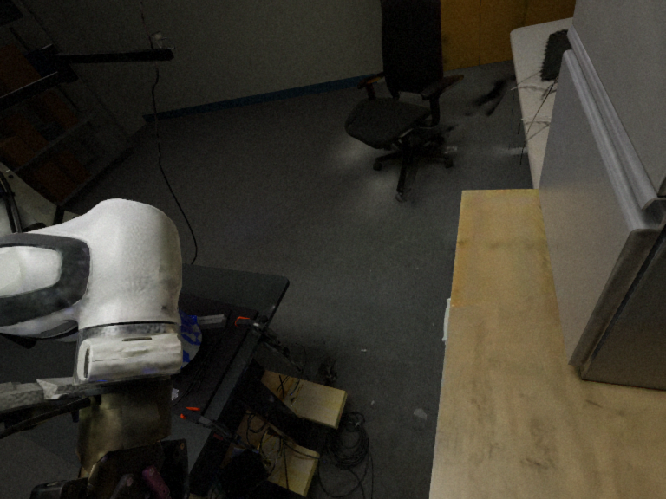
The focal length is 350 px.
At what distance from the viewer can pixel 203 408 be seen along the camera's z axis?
805 millimetres

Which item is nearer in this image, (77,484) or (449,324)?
(77,484)

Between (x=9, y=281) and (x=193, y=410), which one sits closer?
(x=9, y=281)

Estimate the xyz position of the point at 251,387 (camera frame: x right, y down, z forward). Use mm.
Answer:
(-243, 414, 1034)

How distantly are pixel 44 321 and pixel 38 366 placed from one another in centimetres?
103.6

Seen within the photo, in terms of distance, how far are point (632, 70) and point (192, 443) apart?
3.108ft

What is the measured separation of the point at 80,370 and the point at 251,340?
2.107ft

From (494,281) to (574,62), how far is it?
36.4 centimetres

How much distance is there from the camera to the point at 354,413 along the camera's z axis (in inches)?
56.21

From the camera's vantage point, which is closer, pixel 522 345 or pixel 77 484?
pixel 77 484

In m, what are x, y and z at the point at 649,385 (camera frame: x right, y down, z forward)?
(0.427, 0.183, 0.465)

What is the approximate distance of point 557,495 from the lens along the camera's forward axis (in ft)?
1.398

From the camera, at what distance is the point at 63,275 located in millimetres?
298

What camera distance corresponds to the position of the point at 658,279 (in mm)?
326

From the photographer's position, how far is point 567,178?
1.617 ft

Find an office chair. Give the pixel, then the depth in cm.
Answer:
[373,133], 197.5 cm

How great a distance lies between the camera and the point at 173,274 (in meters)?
0.348

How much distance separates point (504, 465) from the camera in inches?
18.11
